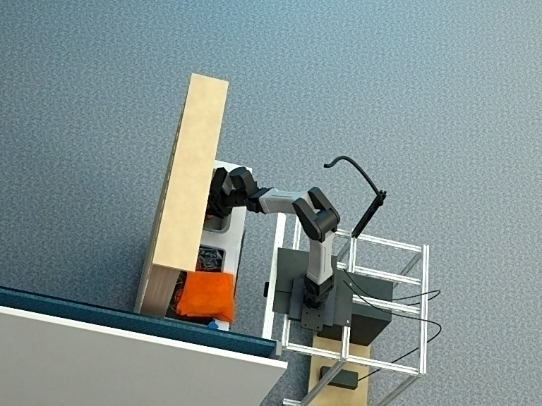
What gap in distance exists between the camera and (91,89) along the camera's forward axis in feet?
12.18

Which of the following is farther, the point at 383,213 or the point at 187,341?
the point at 383,213

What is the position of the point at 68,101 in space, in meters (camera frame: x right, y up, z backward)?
(-0.847, 0.426, -3.659)

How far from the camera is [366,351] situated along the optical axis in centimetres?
332.1

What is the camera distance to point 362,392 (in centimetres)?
323.5

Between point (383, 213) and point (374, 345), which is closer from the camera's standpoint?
point (374, 345)

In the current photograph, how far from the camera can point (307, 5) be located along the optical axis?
4241 millimetres

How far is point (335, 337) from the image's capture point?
10.796ft

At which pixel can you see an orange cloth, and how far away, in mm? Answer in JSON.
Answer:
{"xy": [197, 285], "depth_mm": 2672}

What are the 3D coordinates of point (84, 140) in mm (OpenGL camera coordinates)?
(-763, 255, -3585)

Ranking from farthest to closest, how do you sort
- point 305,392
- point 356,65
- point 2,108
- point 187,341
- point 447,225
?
point 356,65 → point 447,225 → point 2,108 → point 305,392 → point 187,341

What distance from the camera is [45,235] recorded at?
3.34 meters

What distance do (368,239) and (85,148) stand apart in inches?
50.61

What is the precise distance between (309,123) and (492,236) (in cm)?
94.3

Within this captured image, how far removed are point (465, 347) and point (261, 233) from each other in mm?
941

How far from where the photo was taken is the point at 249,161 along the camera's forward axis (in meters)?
3.72

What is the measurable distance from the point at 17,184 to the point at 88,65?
656mm

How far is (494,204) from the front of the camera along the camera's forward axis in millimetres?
3917
